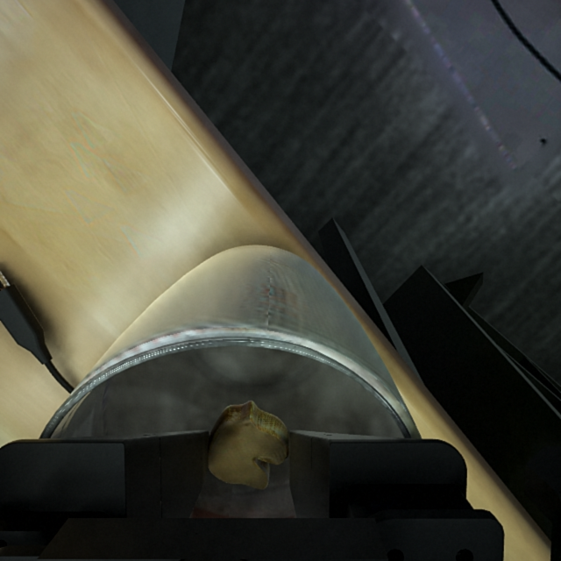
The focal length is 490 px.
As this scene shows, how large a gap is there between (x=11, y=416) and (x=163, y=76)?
0.188 meters

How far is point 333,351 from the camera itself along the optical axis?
4.35 inches

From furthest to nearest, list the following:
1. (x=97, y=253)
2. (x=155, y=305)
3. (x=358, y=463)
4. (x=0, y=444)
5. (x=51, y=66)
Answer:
(x=0, y=444) → (x=97, y=253) → (x=51, y=66) → (x=155, y=305) → (x=358, y=463)

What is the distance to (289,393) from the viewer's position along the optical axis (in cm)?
23.4

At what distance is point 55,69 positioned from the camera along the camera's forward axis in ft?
0.657

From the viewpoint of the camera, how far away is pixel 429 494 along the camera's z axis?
0.098 metres

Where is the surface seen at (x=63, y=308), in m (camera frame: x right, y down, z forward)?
(-0.104, 0.013, 0.235)

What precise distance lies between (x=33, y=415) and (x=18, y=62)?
0.558 ft

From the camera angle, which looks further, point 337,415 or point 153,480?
point 337,415

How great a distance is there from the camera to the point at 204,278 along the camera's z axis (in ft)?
0.502

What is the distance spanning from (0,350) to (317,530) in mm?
222

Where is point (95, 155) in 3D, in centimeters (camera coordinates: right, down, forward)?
(-8.0, -5.4, 21.1)

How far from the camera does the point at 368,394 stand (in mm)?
170

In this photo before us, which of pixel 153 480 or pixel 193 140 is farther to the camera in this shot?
pixel 193 140

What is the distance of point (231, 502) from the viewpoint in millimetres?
181

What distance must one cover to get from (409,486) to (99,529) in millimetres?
61

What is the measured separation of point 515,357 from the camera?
1319 mm
